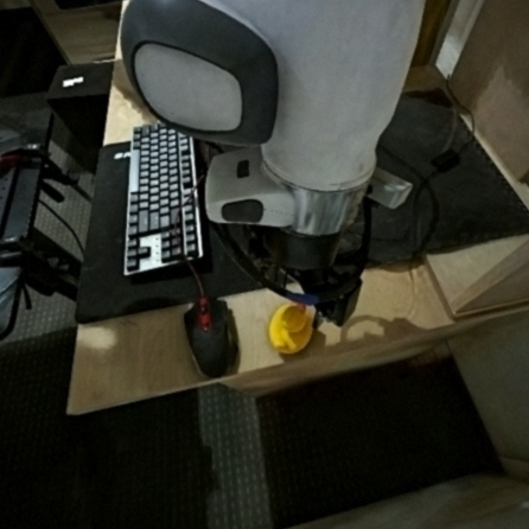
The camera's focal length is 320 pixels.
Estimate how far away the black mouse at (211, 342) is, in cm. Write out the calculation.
Actual size: about 12.1 cm
Edges: (201, 298), (220, 378)
Apparent size = sqrt((220 - 201)^2 + (378 - 298)^2) = 82 px
Distance = focal length * actual size / apparent size = 320 * 12.1 / 82 = 47.2 cm
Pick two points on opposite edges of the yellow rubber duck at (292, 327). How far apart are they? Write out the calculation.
Actual size: about 6.1 cm
Edges: (271, 322), (311, 333)
Apparent size = sqrt((311 - 271)^2 + (333 - 322)^2) = 41 px
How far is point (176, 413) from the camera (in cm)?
109.7
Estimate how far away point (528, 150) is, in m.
0.569
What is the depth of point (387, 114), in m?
0.191
